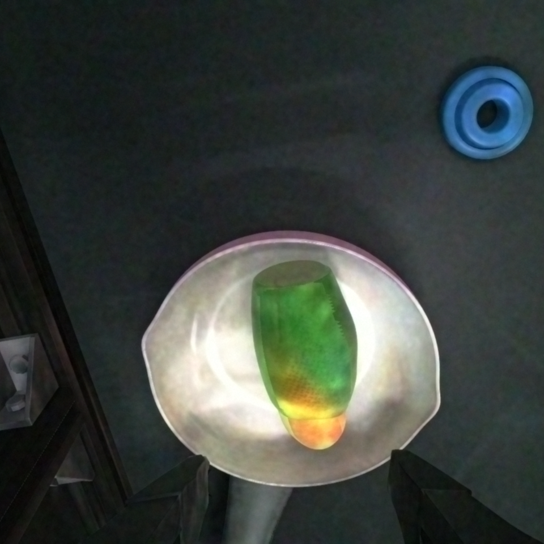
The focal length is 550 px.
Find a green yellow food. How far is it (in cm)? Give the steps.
Pixel: (325, 369)
Edges: (291, 261), (325, 448)
Size in the image = √((325 − 291)² + (448 − 261)²) = 190 px
Real size ≈ 8.0 cm
Distance = focal length × real size ÷ size in the image = 550 × 8.0 ÷ 190 = 23.2 cm
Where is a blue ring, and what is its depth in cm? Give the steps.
Pixel: (472, 92)
Edges: (439, 112), (532, 112)
Size in the image = 532 − 439 = 93 px
Real size ≈ 3.4 cm
Distance = focal length × real size ÷ size in the image = 550 × 3.4 ÷ 93 = 20.1 cm
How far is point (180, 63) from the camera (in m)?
0.207
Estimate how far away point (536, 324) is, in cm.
24.7
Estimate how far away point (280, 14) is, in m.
0.200
